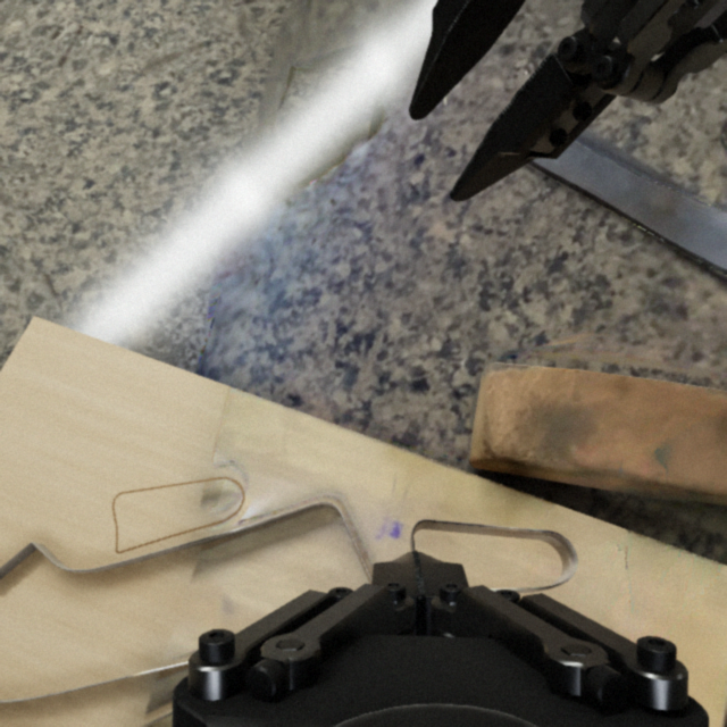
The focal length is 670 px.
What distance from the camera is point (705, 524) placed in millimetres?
285

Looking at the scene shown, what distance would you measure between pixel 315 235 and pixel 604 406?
16.5cm

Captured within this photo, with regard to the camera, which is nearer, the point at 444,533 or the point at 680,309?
the point at 444,533

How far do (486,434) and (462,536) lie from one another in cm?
4.3

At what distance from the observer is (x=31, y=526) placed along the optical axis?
0.28m

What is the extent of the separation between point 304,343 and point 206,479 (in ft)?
0.26

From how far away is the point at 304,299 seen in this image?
330 millimetres

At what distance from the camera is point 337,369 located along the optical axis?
1.037ft

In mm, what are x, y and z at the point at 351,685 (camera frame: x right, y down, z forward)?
(-2, 58, 121)

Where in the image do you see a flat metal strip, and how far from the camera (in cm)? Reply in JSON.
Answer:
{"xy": [659, 210], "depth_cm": 33.7}

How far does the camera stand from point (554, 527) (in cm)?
27.1

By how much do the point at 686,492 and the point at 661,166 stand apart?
0.591ft

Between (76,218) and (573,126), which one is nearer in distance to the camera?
(573,126)

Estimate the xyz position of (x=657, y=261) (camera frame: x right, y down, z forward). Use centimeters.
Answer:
(14.6, -5.0, 33.1)

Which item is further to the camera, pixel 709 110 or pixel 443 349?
pixel 709 110

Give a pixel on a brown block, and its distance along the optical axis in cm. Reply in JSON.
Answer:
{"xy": [573, 414], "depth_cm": 27.1}

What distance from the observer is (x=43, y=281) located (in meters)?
0.34

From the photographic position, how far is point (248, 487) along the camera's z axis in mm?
281

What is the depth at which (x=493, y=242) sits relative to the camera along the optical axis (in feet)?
1.11
